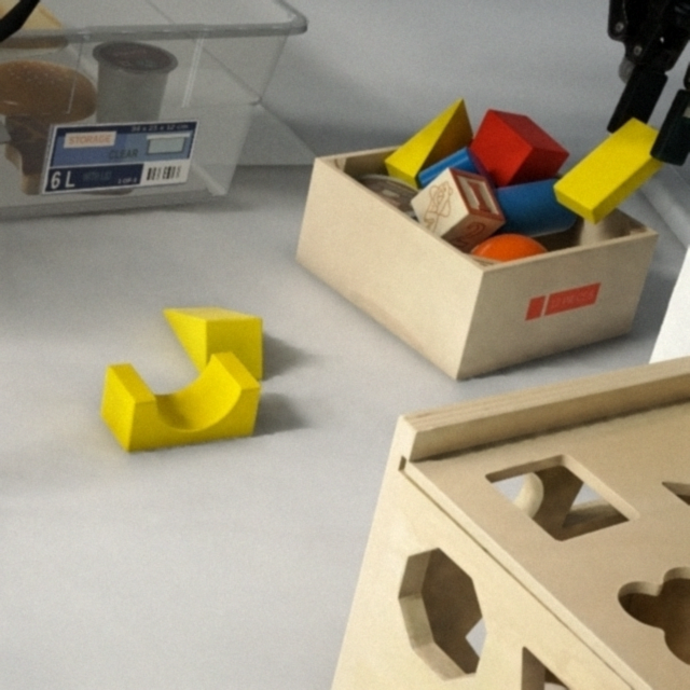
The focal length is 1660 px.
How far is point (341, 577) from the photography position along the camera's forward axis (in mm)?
664

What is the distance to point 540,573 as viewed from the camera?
46.6 cm

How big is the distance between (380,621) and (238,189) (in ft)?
1.584

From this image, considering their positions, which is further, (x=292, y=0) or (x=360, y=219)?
(x=292, y=0)

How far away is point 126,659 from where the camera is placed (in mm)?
598

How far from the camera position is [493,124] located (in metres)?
0.902

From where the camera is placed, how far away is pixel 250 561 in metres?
0.662

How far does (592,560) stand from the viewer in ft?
1.562

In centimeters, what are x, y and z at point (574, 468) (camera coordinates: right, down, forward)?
(7.2, 3.9, 52.2)

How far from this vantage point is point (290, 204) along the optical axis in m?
0.963

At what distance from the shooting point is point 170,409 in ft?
2.404

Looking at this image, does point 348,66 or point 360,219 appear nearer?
point 360,219

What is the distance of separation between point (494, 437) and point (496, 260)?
0.293 meters

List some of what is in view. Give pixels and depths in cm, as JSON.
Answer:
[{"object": "flat yellow block", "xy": [588, 180], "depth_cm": 85.5}, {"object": "yellow arch block", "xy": [197, 414], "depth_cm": 73.1}]

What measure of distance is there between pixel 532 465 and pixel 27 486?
24.8 centimetres

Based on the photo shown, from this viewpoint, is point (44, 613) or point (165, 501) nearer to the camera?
point (44, 613)

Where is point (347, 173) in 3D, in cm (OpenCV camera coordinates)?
(0.1, -9.2, 88.6)

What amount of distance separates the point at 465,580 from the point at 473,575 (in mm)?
68
